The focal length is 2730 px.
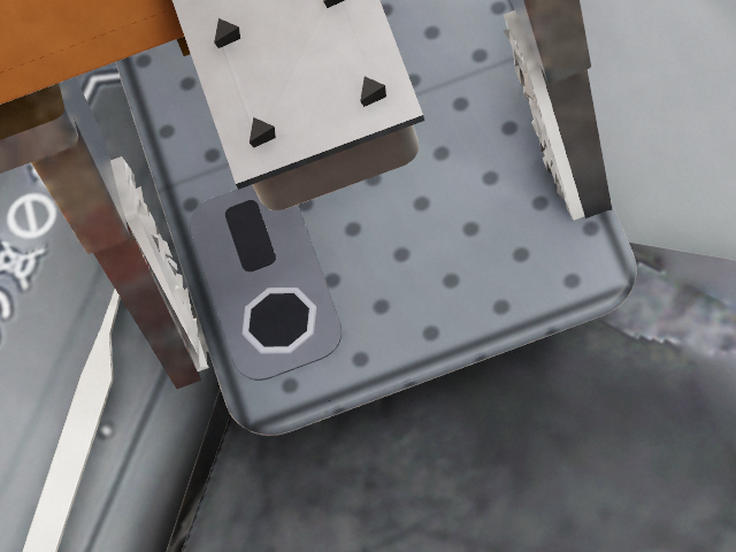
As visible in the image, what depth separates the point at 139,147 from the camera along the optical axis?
1.721ft

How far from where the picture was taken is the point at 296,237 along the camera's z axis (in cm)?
46.3

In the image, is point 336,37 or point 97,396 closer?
point 336,37

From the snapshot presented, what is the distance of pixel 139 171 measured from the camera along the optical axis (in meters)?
0.522

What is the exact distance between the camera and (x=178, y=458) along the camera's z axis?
49.5cm

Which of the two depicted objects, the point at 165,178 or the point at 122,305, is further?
the point at 122,305

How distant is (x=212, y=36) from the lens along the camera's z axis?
1.237 ft

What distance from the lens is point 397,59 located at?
0.372m

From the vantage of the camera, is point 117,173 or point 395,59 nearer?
point 395,59

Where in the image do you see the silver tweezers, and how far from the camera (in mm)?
(54, 504), 490 mm

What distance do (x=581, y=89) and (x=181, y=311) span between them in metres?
0.075

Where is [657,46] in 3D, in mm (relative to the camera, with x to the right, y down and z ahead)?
(55, -44, 519)

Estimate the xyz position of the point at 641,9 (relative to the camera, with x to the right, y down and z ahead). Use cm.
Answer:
(5.2, -5.1, 52.3)

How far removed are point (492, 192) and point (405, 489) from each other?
0.055 meters

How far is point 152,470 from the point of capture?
19.47 inches

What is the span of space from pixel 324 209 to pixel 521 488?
0.059 m

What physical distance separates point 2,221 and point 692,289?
13.4cm

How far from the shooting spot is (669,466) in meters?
0.469
